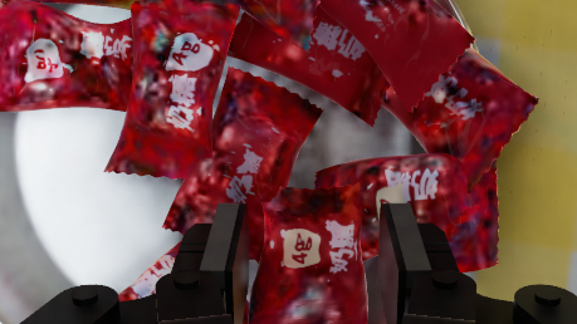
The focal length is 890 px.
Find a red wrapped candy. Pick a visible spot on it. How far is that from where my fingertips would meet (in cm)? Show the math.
Where the fingertips would meet: at (314, 250), depth ≈ 21.0 cm
Red wrapped candy: at (294, 278), depth ≈ 21.3 cm
Forward = object depth − fingertip depth = 21.3 − 21.0 = 0.3 cm
Right of the fingertips ≈ -0.5 cm
Down from the fingertips ≈ 0.7 cm
Total distance = √(forward² + right² + down²) = √(0.3² + (-0.5)² + 0.7²) = 0.9 cm
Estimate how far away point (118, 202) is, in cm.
22.8
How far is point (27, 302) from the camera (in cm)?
21.6
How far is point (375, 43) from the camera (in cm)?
21.7
